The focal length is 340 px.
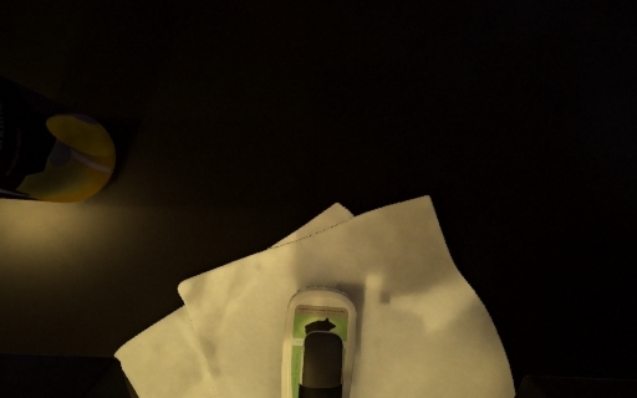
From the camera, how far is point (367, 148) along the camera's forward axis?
0.22 m

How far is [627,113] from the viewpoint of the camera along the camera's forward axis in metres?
0.23

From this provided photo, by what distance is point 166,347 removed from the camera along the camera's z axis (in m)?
0.21

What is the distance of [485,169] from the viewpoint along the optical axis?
0.731 ft

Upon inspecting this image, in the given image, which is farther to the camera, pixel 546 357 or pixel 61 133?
pixel 546 357

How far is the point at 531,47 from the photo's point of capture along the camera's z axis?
22.9 centimetres

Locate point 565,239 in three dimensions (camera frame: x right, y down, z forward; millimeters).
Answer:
(160, 26, 221)

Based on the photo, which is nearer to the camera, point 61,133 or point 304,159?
point 61,133

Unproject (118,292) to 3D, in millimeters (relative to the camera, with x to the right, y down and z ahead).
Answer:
(-125, 59, 212)

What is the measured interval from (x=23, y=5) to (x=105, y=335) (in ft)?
0.72

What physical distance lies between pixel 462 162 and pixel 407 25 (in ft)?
0.32

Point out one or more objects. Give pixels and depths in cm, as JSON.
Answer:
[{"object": "white scrub brush", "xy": [329, 358], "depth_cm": 14.7}]

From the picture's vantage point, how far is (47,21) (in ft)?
0.73

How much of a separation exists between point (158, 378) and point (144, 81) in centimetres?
18.7

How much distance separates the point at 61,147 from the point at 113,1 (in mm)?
122

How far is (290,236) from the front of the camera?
8.46 inches

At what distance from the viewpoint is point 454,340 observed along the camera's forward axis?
0.21 m
